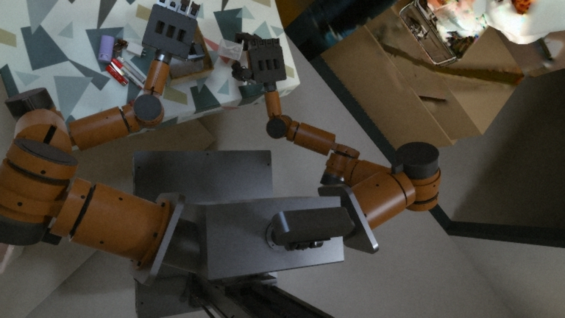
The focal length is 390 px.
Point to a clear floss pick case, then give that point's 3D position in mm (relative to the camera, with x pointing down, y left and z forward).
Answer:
[224,51], at (-386, 207, 1402)

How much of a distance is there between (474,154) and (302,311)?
2.201 m

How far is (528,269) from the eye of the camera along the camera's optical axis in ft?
7.156

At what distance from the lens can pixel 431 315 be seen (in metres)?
2.392

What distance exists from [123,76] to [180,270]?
2.353 feet

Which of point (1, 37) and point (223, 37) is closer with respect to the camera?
point (1, 37)

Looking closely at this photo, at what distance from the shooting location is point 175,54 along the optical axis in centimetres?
108.5

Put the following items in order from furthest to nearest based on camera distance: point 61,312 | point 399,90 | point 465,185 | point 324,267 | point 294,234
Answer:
point 465,185, point 324,267, point 399,90, point 61,312, point 294,234

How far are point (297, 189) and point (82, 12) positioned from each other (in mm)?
1273

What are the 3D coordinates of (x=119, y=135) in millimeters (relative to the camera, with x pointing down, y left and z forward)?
(-66, 448, 1074)

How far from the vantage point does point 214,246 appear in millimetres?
827

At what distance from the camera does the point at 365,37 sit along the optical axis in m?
1.893

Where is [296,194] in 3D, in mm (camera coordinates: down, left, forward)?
(191, -77, 2095)

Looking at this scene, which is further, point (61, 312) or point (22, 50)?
point (61, 312)

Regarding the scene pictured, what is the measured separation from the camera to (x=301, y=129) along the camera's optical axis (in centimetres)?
140.8

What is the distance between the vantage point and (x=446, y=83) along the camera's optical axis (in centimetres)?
176.9

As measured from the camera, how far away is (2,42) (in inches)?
47.09

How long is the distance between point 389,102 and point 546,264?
1.174 metres
